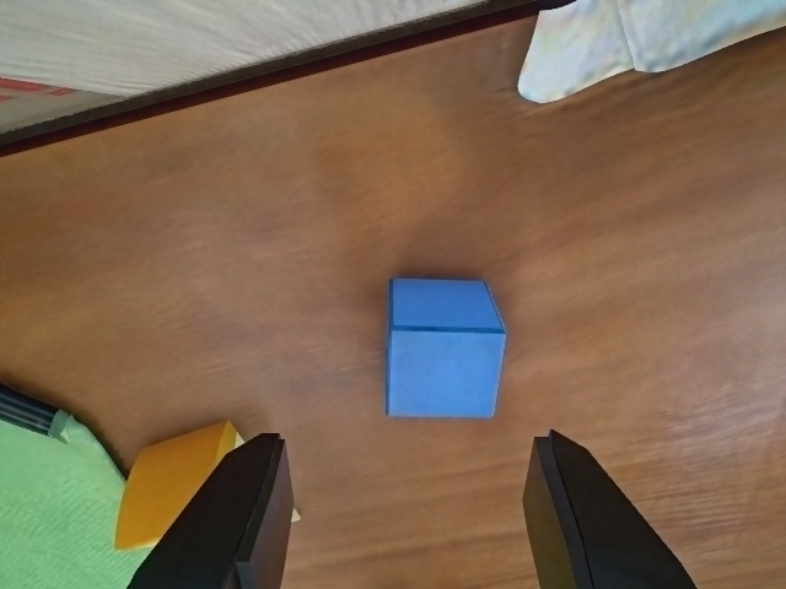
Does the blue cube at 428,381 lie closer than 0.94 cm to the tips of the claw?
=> Nope.
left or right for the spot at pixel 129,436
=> left
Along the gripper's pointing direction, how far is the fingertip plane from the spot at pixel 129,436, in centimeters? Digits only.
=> 5.0
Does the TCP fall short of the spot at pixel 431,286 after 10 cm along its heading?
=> Nope.
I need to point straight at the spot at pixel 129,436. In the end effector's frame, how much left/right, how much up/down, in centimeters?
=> left 9.8 and down 4.3
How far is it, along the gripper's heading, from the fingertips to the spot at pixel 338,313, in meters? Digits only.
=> 0.051
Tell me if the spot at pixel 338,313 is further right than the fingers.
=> Nope.
